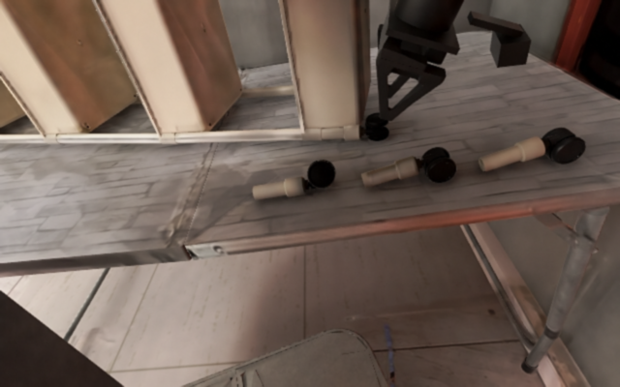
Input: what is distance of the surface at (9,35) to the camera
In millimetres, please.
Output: 434 mm
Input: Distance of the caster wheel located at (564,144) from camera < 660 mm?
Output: Yes
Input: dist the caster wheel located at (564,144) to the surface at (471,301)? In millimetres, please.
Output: 525 mm
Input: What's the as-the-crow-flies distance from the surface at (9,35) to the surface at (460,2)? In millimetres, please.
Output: 558 mm
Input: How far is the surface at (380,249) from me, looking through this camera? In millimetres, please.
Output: 881 mm
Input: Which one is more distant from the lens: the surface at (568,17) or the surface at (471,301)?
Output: The surface at (471,301)
